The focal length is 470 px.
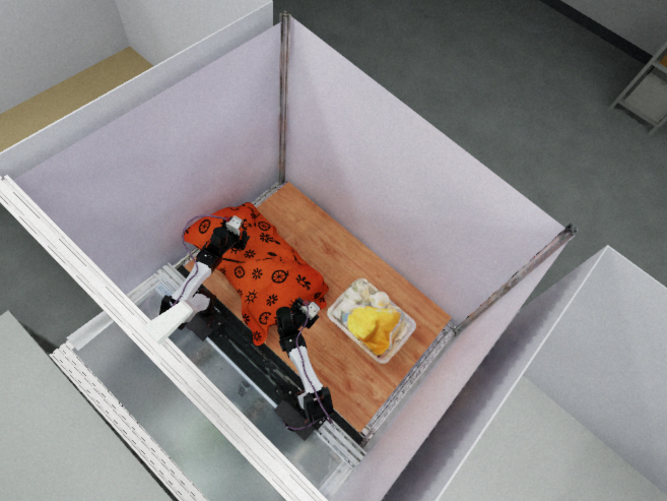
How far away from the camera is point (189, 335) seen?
2062 mm

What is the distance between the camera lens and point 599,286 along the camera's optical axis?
4.852 ft

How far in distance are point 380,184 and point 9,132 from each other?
1955 millimetres

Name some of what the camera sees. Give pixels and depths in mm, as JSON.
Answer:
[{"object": "white container", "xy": [330, 315], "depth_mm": 2069}, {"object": "yellow cloth", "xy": [375, 328], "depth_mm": 2021}]

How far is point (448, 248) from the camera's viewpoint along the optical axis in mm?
1919

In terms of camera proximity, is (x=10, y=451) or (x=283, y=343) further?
(x=10, y=451)

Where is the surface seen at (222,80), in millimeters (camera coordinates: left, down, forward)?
(390, -598, 1653)

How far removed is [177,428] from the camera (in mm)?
1887

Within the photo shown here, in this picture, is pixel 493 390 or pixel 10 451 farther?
pixel 10 451

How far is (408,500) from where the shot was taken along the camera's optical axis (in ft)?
3.90

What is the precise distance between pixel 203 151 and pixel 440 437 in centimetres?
134.4

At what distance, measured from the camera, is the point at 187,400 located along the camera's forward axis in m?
1.94

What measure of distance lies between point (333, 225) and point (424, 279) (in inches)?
21.51

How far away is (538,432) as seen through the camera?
203.9cm

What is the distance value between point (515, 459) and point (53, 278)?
2749 mm

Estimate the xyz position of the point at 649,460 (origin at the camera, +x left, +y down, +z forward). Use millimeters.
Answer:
(-1304, 868, 1903)

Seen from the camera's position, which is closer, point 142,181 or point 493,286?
point 142,181

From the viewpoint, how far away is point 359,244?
93.28 inches
